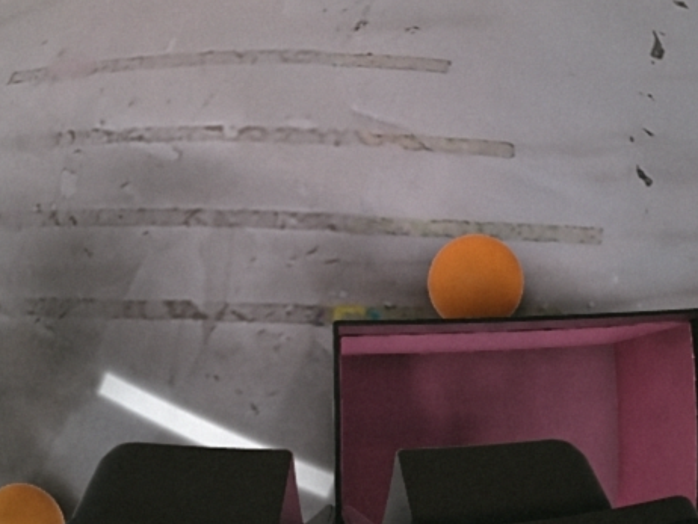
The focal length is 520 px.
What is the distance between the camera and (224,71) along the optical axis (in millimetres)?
253

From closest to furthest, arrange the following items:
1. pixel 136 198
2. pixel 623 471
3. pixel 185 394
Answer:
pixel 623 471 → pixel 185 394 → pixel 136 198

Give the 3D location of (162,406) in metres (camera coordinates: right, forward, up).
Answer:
(-0.083, 0.215, -0.065)

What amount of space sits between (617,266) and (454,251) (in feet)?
0.322

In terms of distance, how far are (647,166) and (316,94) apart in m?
0.181

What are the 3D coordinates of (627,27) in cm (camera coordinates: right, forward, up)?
(17.4, 26.8, 14.5)

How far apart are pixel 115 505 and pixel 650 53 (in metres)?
0.340

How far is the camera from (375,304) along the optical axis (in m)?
0.228

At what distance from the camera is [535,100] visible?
9.95 inches

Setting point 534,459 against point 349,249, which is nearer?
point 534,459

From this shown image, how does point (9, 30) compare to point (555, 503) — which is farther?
point (9, 30)

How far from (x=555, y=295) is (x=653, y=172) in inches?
3.74

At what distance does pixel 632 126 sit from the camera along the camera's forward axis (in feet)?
0.825

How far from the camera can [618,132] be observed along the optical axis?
0.250m

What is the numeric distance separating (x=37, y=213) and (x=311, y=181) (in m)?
0.145

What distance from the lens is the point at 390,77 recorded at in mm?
254

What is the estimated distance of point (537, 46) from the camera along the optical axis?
0.261 m

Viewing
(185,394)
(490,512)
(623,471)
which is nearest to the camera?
(490,512)

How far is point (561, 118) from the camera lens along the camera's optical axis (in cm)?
25.1

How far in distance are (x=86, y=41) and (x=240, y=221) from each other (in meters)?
0.154

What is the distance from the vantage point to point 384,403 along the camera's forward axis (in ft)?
0.637

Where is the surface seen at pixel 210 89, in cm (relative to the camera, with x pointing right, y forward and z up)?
(-7.1, 25.1, 8.9)

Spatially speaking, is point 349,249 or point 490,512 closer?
point 490,512
